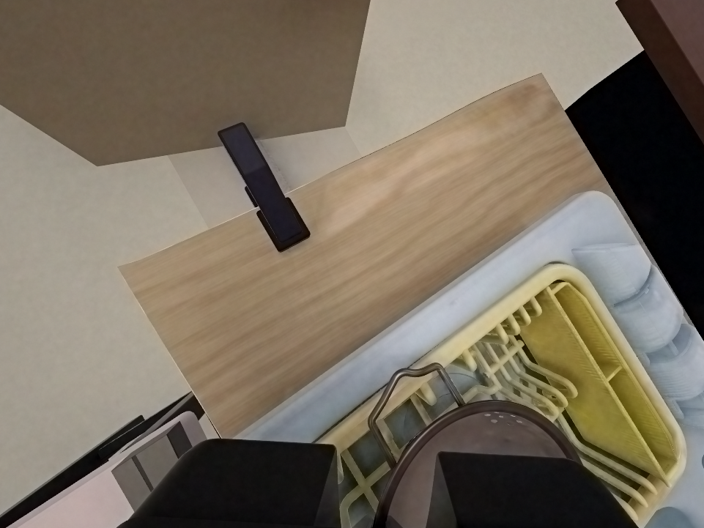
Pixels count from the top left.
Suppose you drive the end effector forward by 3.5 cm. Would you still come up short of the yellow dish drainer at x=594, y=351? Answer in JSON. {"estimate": true}
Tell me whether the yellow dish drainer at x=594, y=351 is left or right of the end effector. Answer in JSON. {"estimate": "right"}
